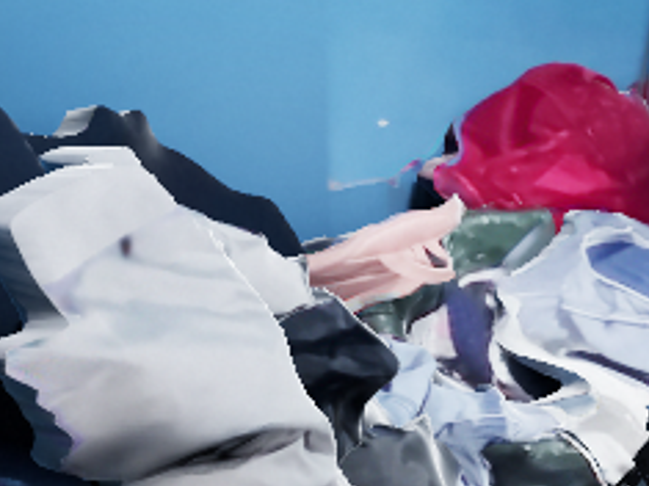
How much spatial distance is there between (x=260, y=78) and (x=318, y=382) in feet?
2.63

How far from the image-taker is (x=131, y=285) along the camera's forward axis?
1.05 m

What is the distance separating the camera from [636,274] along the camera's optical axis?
1.66 metres

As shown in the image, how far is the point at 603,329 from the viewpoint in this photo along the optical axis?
5.498 feet

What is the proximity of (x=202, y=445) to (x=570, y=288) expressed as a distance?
0.78 m

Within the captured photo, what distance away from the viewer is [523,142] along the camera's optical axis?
6.200ft

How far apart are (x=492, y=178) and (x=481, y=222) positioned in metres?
0.09

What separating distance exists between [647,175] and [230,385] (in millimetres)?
947

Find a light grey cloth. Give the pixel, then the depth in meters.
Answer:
[167,352], 1.024 meters

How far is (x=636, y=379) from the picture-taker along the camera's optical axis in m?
1.62

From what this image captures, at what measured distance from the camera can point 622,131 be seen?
187.1 centimetres

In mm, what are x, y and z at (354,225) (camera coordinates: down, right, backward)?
(-26, 43, -2102)

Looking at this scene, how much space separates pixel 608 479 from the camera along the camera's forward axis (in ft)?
5.04

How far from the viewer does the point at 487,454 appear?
158.2cm

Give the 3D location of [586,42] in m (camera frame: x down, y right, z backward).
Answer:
(-0.256, 0.335, -1.888)
